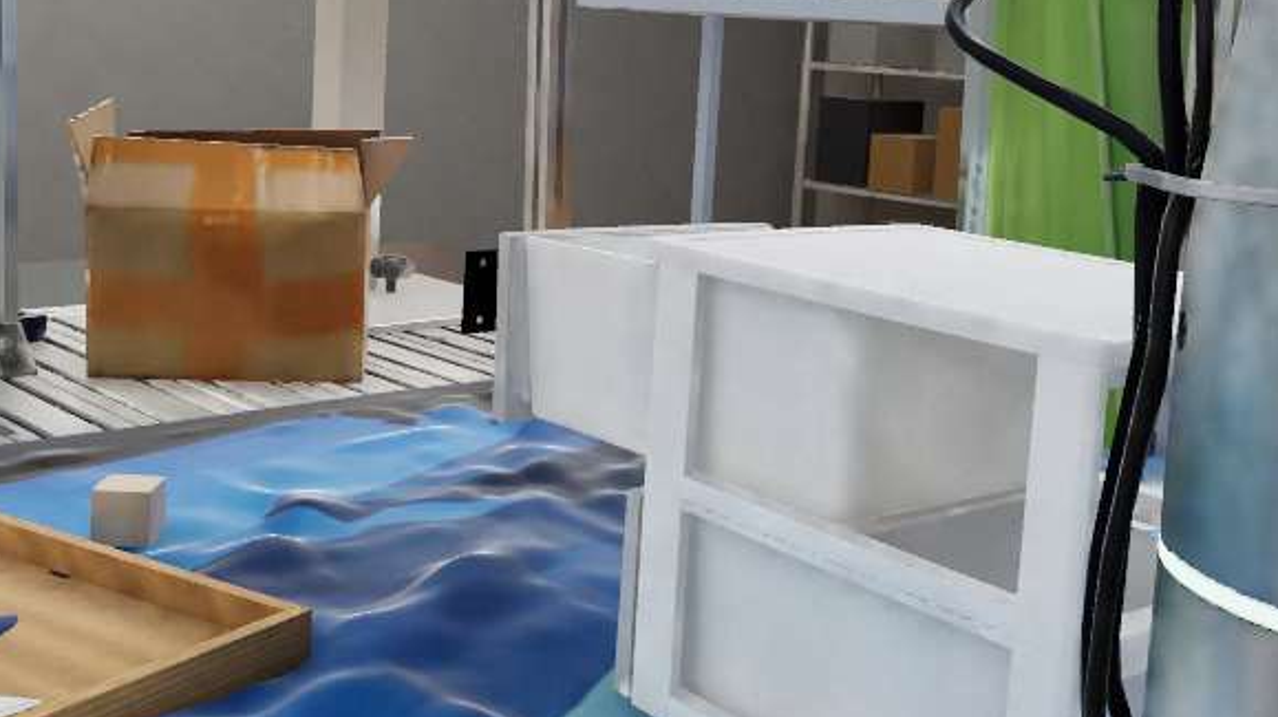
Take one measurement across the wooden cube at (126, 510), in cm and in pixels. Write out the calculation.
True size ≈ 3.8 cm
Edge pixels: (91, 510), (165, 510)
Size in the image = 165 − 91 = 74 px
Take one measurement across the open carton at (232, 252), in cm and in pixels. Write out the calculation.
True size ≈ 20.8 cm
Edge pixels: (83, 236), (368, 267)
Size in the image = √((368 − 83)² + (267 − 236)²) = 287 px
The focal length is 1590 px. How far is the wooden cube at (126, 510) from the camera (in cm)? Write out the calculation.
Distance from the camera = focal length × true size / size in the image = 1590 × 3.8 / 74 = 81.6 cm
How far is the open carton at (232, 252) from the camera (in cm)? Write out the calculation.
Distance from the camera = focal length × true size / size in the image = 1590 × 20.8 / 287 = 115.2 cm
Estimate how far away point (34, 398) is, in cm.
113.0
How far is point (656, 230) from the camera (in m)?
0.802
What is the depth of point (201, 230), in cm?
119.9
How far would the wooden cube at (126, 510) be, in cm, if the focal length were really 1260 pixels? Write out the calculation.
Distance from the camera = focal length × true size / size in the image = 1260 × 3.8 / 74 = 64.7 cm
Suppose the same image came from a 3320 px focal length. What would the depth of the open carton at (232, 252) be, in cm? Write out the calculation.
Distance from the camera = focal length × true size / size in the image = 3320 × 20.8 / 287 = 240.6 cm
